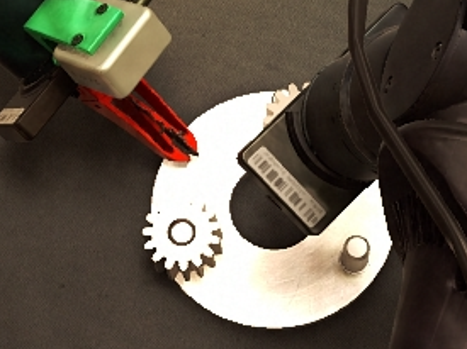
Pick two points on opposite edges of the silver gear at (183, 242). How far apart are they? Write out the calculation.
True span ≈ 4.4 cm
Endpoints: (172, 195), (191, 272)
Span in pixels = √((191 - 172)² + (272 - 195)²) = 79 px
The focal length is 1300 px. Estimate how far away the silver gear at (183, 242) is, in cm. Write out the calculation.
Distance = focal length · true span / span in pixels = 1300 · 4.4 / 79 = 72.4 cm
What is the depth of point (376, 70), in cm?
48.4
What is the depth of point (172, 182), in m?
0.729
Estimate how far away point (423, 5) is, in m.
0.452
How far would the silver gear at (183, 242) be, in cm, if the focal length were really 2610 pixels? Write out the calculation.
Distance = focal length · true span / span in pixels = 2610 · 4.4 / 79 = 145.4 cm
